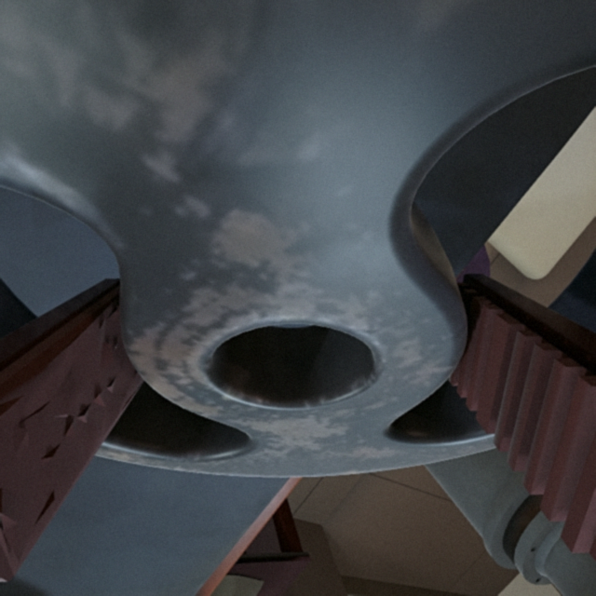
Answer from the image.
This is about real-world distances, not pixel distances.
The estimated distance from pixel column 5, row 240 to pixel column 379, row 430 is 13.5 cm.
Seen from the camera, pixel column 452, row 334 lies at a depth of 6.0 cm.
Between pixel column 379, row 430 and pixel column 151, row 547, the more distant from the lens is pixel column 151, row 547.
